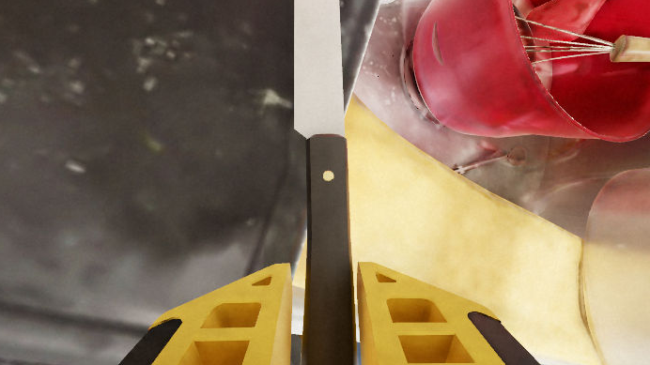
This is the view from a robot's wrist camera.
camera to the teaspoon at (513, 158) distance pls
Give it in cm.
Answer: 41.4
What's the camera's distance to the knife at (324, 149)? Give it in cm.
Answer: 9.4
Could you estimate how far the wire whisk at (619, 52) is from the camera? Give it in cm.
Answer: 28.1
